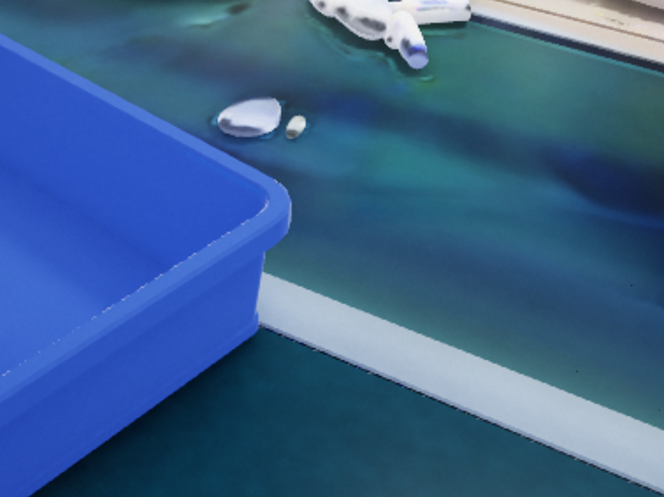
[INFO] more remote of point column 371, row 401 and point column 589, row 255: Point column 589, row 255.
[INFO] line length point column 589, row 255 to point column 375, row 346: 18 centimetres.
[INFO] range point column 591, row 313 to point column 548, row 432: 12 centimetres.
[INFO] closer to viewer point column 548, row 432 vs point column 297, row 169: Point column 548, row 432.
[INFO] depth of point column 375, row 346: 70 centimetres.
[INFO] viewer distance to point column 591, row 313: 74 centimetres.
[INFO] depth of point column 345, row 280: 76 centimetres.
